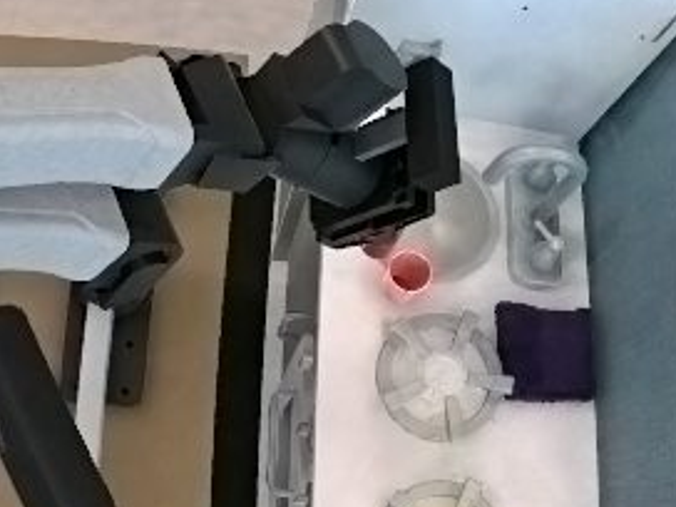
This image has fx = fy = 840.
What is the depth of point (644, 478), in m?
0.784
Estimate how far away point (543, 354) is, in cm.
87.6
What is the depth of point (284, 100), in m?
0.489
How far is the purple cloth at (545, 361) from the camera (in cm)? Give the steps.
True span ≈ 10.3 cm
Opposite edges: (545, 308), (545, 404)
Apparent span = 404 − 308 = 96 px
Depth = focal length × true span ÷ apparent span = 840 × 10.3 ÷ 96 = 90.1 cm
